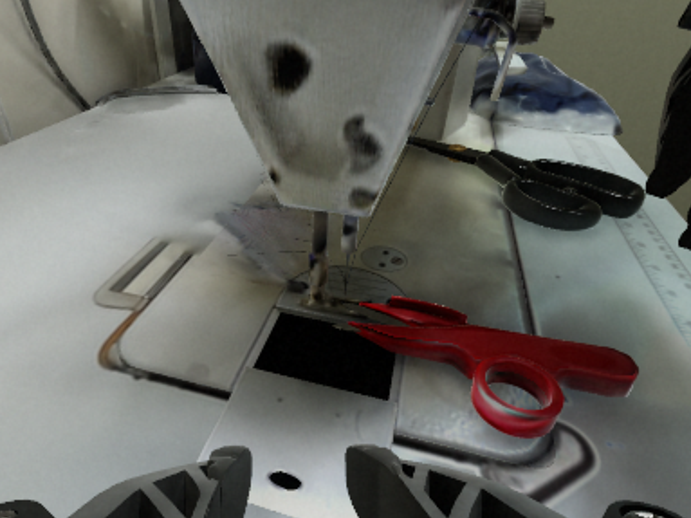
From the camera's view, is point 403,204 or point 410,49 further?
point 403,204

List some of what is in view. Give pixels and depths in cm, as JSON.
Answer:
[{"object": "red thread snips", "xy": [489, 356], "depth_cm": 19.6}, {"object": "black scissors", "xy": [560, 197], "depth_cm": 33.0}]

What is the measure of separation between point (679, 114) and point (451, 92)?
0.772 ft

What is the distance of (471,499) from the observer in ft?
0.246

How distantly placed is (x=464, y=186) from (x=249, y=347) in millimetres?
225

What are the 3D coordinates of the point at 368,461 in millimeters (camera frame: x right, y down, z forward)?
(4, 42, 101)

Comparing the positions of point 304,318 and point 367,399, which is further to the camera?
point 304,318

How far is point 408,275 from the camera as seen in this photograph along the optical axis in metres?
0.259

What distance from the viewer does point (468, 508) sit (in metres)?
0.072

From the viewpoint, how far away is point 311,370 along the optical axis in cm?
19.5

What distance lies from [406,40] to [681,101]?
0.415ft

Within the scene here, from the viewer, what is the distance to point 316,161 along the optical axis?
0.165m

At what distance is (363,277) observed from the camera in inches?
9.99

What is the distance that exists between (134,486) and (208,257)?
195 mm

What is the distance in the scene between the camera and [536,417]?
17.3cm

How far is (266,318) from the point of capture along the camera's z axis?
22.0 centimetres

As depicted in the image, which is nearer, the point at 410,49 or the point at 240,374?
the point at 410,49

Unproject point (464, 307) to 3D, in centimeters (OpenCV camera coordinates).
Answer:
(5.5, 2.3, 23.9)
